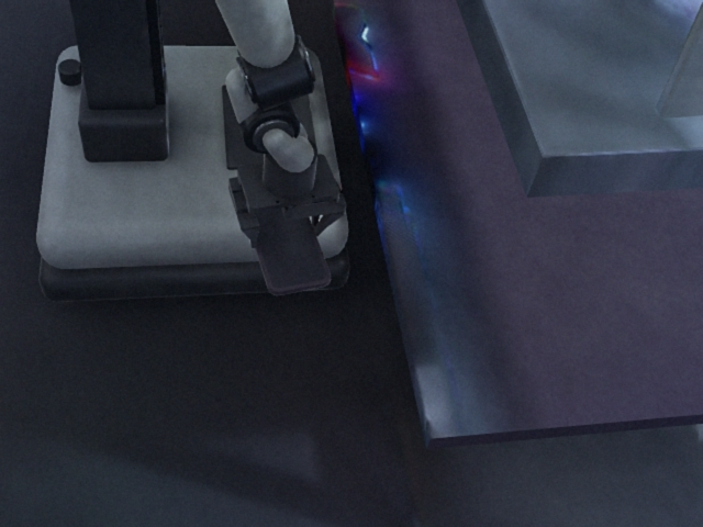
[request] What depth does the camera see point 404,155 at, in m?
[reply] 1.35 metres.
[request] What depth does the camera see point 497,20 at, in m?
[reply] 0.64 metres.
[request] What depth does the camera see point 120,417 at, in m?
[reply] 1.26 metres.
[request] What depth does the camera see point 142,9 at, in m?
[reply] 1.13 metres.
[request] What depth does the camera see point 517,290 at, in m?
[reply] 1.21 metres.
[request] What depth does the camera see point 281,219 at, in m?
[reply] 1.01 metres.
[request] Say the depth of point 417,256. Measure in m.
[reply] 1.23 metres.
